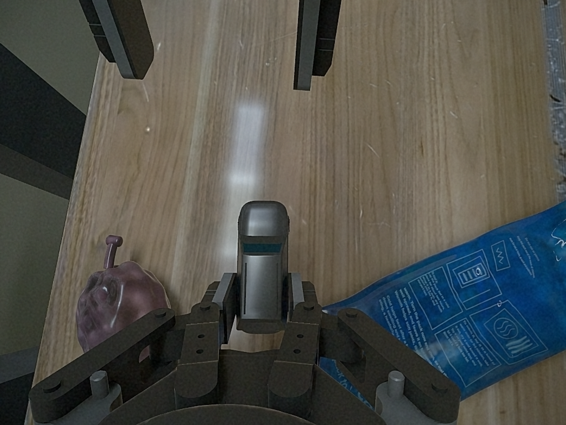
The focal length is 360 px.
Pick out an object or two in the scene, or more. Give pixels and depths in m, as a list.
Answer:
- grey toy car [272,253]: 0.194 m

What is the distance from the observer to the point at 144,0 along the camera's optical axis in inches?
15.25

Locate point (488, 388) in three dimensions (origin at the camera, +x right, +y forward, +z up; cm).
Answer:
(17.5, 31.0, -15.0)

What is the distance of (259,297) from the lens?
189mm

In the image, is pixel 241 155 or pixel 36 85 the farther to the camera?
pixel 36 85

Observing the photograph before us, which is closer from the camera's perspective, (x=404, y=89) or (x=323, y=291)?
(x=323, y=291)

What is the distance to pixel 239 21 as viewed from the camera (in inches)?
15.01

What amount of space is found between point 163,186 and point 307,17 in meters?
0.262

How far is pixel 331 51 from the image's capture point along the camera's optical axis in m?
0.132

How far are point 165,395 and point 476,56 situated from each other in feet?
1.346

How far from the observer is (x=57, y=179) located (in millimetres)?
732

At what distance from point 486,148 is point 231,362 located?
0.332 metres

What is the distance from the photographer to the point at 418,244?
33.4 centimetres

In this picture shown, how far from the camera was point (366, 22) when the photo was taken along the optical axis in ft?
1.246

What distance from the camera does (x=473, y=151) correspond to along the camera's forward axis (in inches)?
13.82

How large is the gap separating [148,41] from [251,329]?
144 mm

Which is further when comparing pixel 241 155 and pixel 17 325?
pixel 17 325

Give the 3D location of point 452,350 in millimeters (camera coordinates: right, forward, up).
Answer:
(142, 303, -115)
